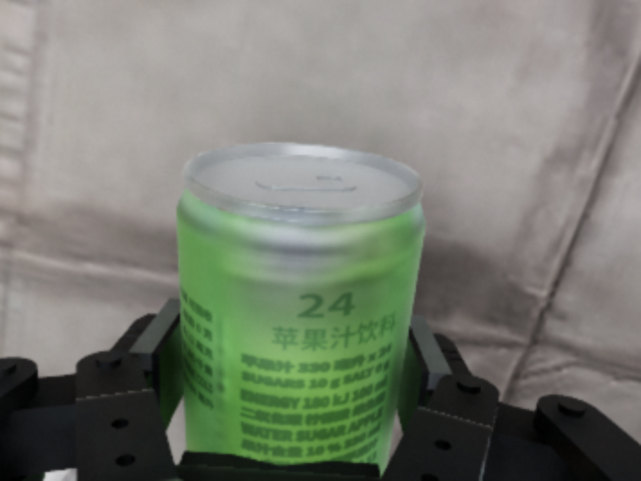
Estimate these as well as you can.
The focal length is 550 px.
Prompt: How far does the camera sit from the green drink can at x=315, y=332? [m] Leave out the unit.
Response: 0.108

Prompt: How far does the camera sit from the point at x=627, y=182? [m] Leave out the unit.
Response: 0.197

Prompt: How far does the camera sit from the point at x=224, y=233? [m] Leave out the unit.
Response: 0.105

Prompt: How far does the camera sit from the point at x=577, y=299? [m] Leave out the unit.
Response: 0.207

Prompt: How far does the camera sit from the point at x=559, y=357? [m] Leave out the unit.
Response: 0.211

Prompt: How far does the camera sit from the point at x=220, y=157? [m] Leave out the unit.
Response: 0.137

